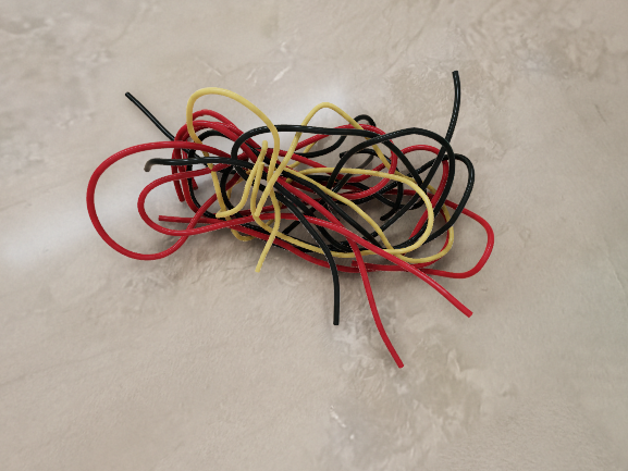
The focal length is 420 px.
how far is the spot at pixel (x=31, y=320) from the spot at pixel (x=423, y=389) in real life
8.3 inches.
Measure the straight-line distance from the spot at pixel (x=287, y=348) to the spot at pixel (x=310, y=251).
2.1 inches.
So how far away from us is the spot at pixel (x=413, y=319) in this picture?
9.3 inches.
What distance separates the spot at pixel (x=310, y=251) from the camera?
9.3 inches.
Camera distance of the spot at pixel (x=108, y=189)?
9.6 inches.
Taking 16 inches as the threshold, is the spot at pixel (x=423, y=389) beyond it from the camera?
No.
